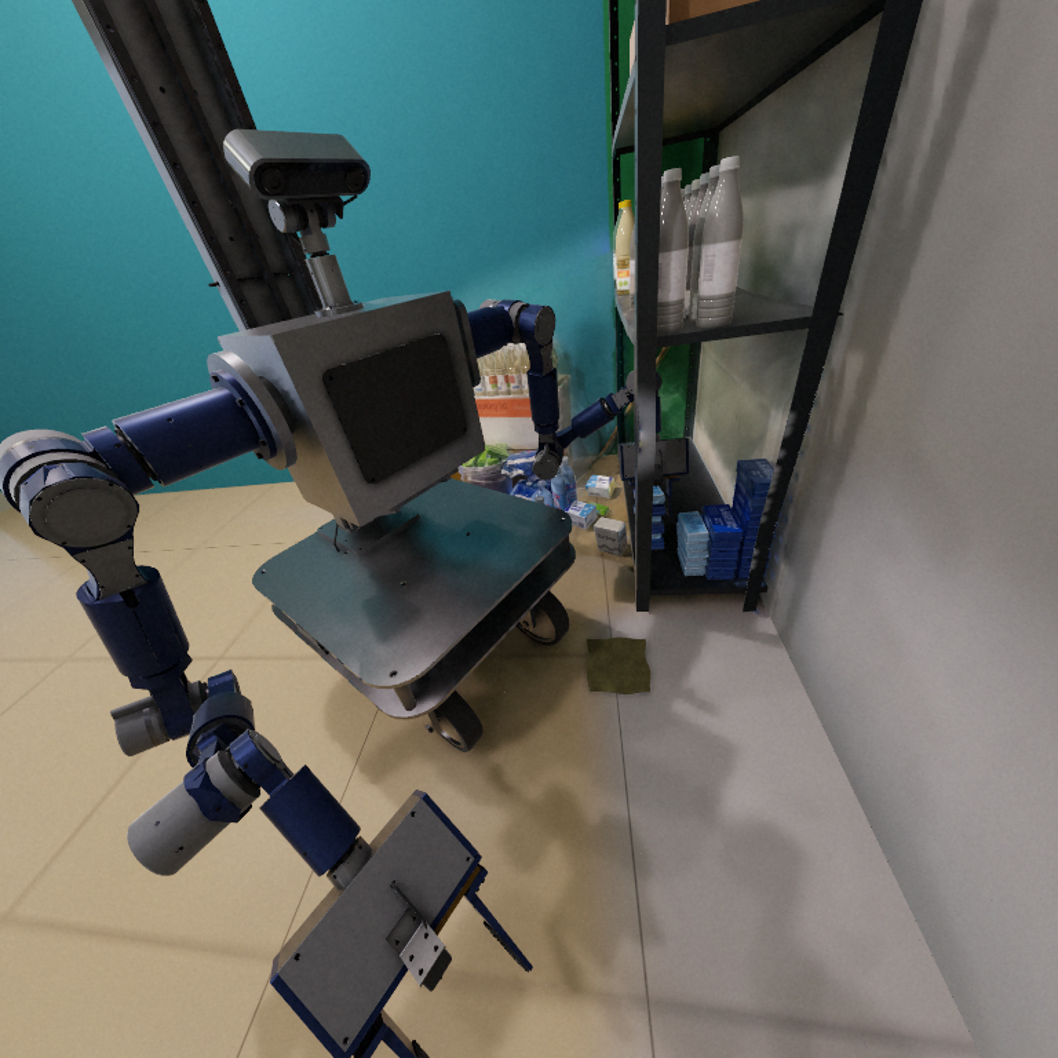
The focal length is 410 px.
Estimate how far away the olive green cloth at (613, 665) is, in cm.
95.2
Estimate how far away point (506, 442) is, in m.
1.61
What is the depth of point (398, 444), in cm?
61.8
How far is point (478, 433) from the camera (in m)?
0.75
